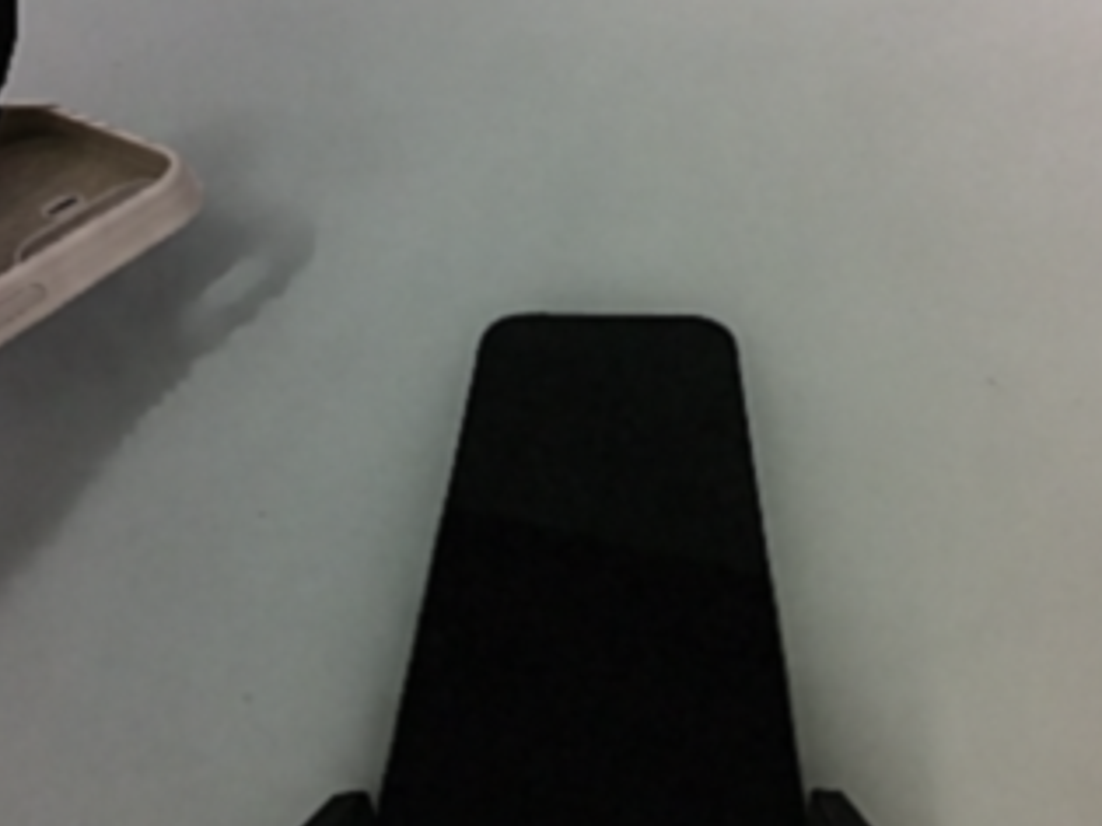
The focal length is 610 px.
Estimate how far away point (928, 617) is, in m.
0.152
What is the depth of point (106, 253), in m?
0.143
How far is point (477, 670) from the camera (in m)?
0.113
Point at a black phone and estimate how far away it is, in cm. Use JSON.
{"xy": [617, 715], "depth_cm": 10.9}
